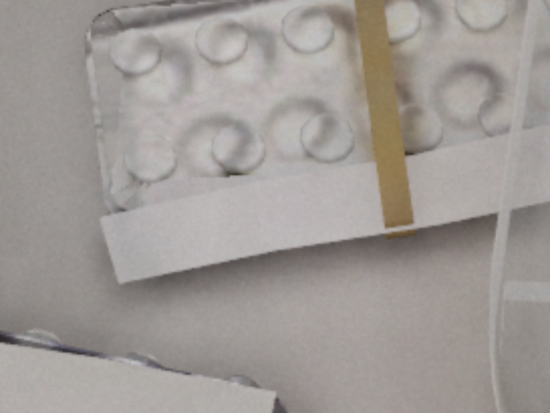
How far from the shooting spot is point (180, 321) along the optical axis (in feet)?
1.659

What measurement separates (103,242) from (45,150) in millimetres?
18

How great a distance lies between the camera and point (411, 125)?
50.8 cm

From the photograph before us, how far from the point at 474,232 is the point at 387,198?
1.4 centimetres

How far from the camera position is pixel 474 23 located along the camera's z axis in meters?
0.515

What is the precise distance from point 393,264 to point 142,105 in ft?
0.144

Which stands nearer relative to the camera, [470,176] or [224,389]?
[224,389]

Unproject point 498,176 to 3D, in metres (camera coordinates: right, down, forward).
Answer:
(0.030, -0.004, 0.500)

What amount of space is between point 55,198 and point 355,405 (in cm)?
5.5

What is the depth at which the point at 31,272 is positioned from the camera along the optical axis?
51.3 cm

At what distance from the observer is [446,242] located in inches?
19.87

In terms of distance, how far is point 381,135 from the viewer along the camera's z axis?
0.505 m

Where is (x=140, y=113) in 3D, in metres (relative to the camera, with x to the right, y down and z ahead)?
(-0.019, -0.013, 0.519)

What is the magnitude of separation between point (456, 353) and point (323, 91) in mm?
44

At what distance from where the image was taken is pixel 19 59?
1.738 ft

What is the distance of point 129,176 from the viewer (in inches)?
20.25

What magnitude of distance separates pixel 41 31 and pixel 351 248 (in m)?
0.059

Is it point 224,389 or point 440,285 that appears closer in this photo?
point 224,389

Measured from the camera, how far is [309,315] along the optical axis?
1.650ft

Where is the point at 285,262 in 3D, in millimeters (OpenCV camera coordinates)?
(1, 8, 507)

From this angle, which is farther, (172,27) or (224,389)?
(172,27)
